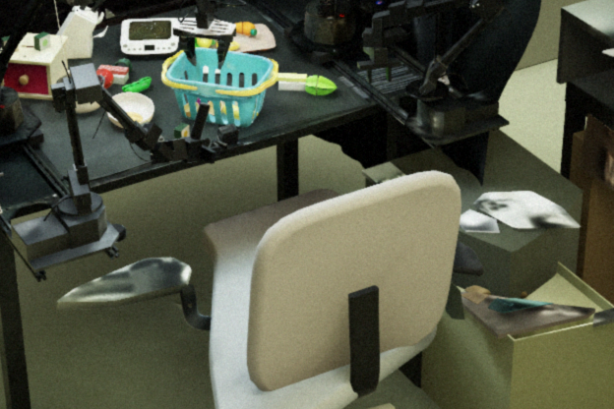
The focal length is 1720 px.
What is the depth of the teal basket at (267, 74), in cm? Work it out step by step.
True span: about 25.6 cm
Opposite edges: (161, 78), (265, 93)
Span in the image = sqrt((265 - 161)^2 + (93 - 78)^2) = 105 px
Distance from the camera = focal length * true span / span in the image = 1720 * 25.6 / 105 = 419.4 cm
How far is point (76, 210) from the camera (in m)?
3.709
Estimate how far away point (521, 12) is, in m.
4.148
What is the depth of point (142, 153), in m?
4.102
